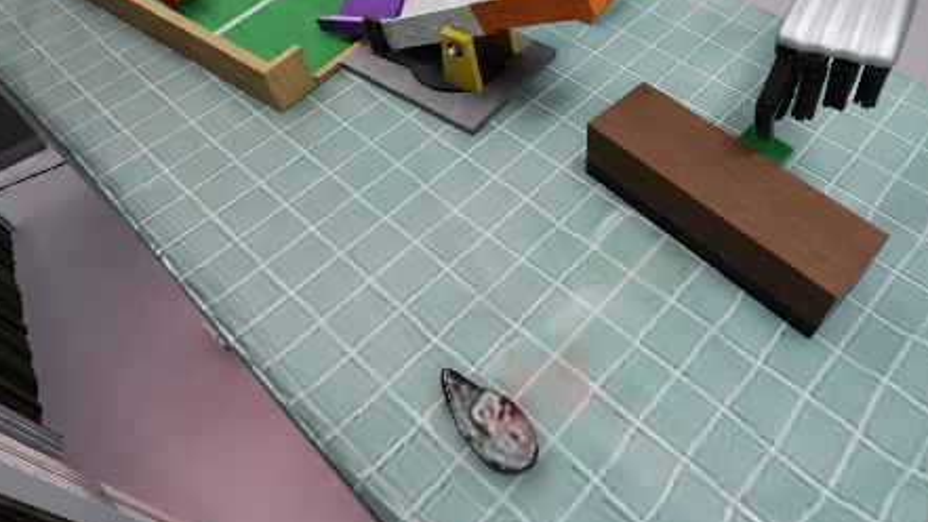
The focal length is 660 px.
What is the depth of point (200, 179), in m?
0.593
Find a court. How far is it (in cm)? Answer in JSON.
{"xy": [261, 15], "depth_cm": 73.5}
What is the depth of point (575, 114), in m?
0.639
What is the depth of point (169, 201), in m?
0.579
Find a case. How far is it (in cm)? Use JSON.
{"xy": [684, 194], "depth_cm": 50.0}
